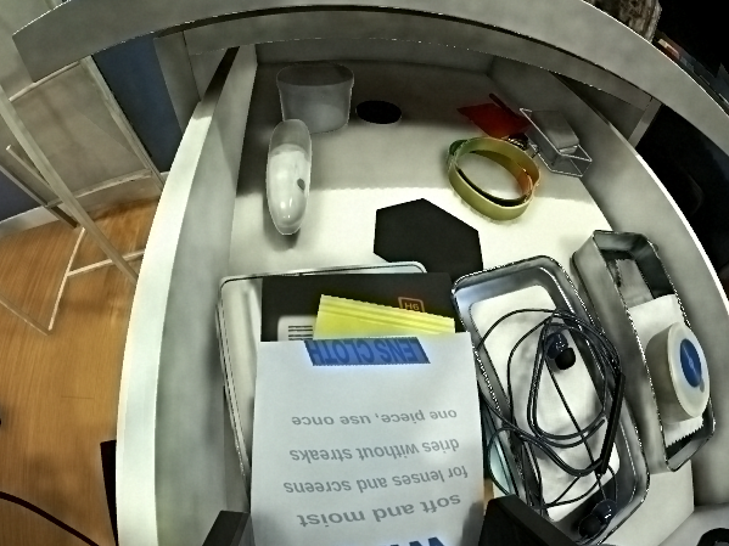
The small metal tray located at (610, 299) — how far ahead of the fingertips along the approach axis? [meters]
0.066 m.

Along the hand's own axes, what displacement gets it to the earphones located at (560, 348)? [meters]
0.104 m to the right, 0.039 m up, 0.061 m forward.

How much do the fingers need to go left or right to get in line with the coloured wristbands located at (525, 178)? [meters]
0.134 m to the right.

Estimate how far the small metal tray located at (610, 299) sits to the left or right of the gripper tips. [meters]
0.153 m to the right.

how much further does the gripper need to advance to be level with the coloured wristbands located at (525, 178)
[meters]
0.115 m.

